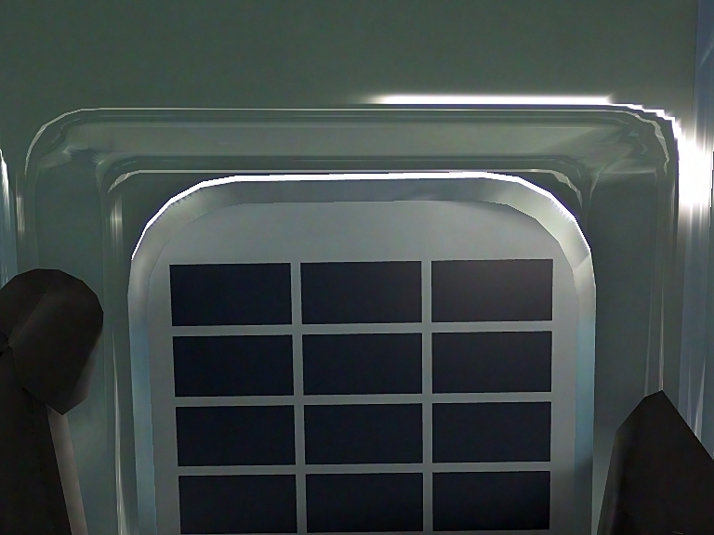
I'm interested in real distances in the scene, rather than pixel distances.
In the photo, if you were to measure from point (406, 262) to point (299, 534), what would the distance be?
33 mm

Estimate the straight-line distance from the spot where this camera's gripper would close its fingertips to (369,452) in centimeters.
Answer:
1.4

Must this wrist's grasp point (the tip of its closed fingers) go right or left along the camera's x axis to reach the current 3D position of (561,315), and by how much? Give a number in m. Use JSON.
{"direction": "right", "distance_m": 0.022}

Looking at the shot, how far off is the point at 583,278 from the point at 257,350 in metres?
0.037

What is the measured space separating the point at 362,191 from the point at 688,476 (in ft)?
0.150

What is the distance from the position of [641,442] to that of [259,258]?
4.7cm

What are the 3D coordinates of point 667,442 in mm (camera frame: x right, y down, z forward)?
(34, 19, 87)

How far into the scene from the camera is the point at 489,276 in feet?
0.283

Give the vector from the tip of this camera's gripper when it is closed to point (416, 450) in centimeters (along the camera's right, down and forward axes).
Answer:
(0.6, -0.2, -1.4)

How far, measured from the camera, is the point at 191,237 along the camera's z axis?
0.086 meters

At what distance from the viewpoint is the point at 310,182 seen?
0.087 m

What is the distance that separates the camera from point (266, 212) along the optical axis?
86 mm

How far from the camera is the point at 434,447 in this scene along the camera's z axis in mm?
88

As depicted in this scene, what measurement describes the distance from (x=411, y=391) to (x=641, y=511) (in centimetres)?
2.6

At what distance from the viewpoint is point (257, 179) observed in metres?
0.087

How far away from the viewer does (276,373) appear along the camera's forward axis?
8.8 cm

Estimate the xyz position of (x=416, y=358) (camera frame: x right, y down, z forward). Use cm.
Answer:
(0.7, 1.0, 8.7)

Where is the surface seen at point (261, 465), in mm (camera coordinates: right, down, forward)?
(-11, 22, 89)

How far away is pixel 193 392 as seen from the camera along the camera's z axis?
0.088 metres

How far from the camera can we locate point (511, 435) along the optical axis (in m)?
0.088
